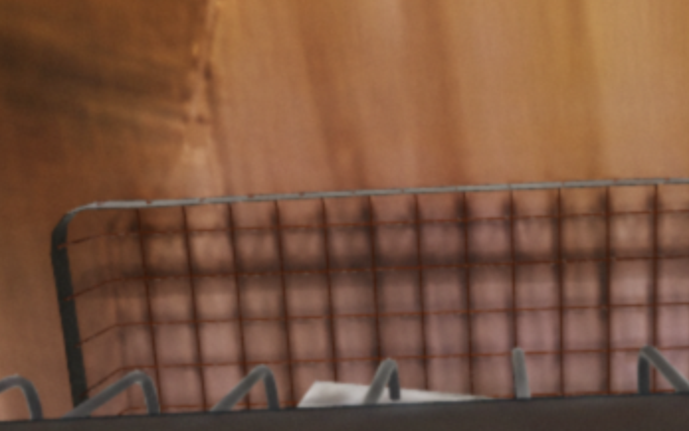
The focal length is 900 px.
Query: Which object lies further away from the lens, the point at column 206, row 426 or the point at column 64, row 240?
Result: point at column 64, row 240
Query: depth from camera for the black wire organizer located at column 662, row 428
(in mm) Just the number.
Result: 93
Query: Range to the point at column 545, row 420, in mm? Just the number.
Result: 98
Query: nearer the camera? the point at column 412, row 414 or the point at column 72, row 380
Result: point at column 412, row 414
Query: Next, the distance between the point at column 206, row 426 and the black wire organizer located at column 662, row 428. (in mm) Just the number.
Result: 53
